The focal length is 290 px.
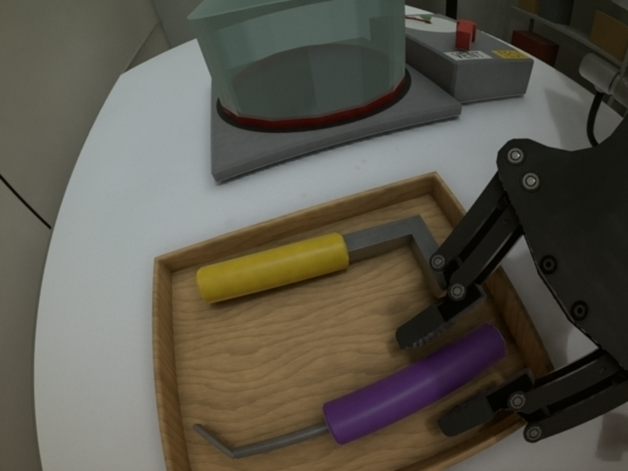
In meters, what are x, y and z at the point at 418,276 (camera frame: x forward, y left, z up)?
(0.119, -0.045, -0.018)

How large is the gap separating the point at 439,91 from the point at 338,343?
0.640 feet

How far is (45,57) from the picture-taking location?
0.714ft

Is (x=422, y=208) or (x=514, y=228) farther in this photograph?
(x=422, y=208)

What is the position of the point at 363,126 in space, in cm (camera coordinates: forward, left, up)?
(17.6, -3.2, 7.0)

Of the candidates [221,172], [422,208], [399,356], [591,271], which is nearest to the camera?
[591,271]

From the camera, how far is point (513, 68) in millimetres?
175

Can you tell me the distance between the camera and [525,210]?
6.8 centimetres

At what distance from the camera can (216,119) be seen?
210mm

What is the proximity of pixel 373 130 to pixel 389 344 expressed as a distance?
0.135 metres

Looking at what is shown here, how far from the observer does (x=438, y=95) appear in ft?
0.619

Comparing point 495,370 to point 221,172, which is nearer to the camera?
point 495,370

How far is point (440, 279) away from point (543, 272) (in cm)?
4.8

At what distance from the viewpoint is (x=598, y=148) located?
5.3 cm

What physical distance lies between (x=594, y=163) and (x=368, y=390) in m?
0.100

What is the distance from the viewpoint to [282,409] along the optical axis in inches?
3.78

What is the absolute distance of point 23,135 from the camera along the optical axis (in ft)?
0.592
